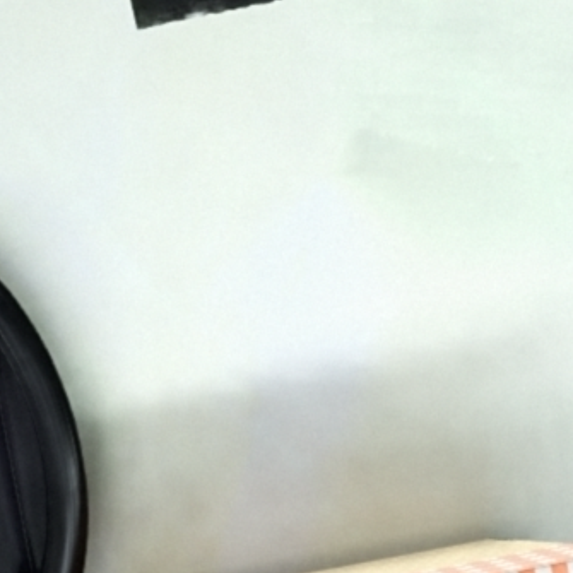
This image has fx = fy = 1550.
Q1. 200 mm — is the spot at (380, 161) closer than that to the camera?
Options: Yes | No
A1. No

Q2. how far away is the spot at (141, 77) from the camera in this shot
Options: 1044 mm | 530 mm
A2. 530 mm

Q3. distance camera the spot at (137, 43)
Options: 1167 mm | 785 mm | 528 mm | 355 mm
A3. 528 mm

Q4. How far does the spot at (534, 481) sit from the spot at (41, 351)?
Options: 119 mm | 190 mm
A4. 190 mm

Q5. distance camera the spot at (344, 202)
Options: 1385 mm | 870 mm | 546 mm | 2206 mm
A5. 546 mm

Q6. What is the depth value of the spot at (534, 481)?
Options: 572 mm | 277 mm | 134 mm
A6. 572 mm

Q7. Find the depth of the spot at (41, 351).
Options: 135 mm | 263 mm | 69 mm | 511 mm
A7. 511 mm

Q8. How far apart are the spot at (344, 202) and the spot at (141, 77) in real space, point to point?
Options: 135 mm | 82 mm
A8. 82 mm

